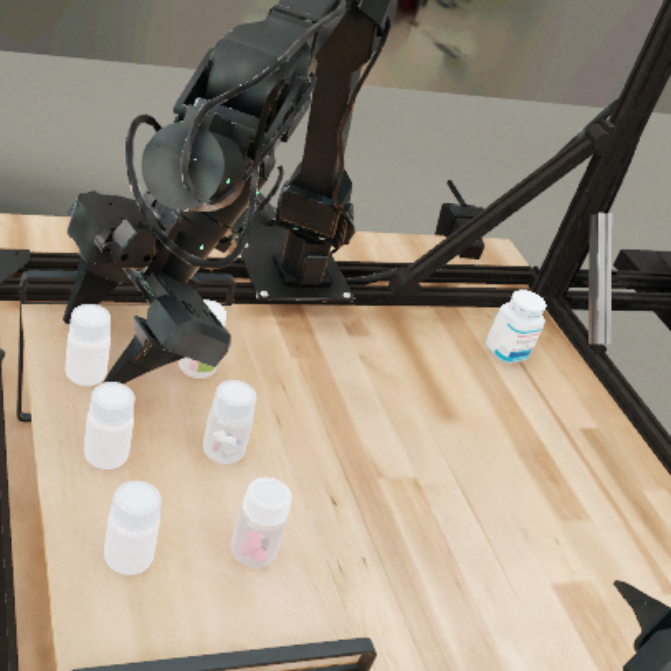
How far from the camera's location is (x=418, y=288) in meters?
1.220

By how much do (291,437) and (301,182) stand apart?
0.960ft

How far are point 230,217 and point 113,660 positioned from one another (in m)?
0.329

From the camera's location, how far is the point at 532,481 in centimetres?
102.0

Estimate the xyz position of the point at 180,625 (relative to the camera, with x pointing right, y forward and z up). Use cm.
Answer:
(-10.0, 59.3, -18.9)

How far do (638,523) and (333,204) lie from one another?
47.7cm

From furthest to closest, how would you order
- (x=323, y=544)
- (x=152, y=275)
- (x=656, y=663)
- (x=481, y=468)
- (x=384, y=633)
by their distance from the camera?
1. (x=481, y=468)
2. (x=323, y=544)
3. (x=384, y=633)
4. (x=152, y=275)
5. (x=656, y=663)

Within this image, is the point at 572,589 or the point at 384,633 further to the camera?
the point at 572,589

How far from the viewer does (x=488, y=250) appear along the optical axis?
1409 millimetres

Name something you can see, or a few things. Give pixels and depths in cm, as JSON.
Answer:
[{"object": "small white medicine bottle", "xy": [85, 357], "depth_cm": 72.9}]

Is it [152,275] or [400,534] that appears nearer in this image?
[152,275]

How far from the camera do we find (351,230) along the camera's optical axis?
1.129m

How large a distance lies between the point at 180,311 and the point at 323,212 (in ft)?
1.423

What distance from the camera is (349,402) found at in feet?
3.446

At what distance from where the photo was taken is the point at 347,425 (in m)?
1.018

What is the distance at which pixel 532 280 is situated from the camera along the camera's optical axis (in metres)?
1.340

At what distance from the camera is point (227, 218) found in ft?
2.307

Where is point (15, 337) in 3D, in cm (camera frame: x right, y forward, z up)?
(-35.0, 99.7, -0.2)
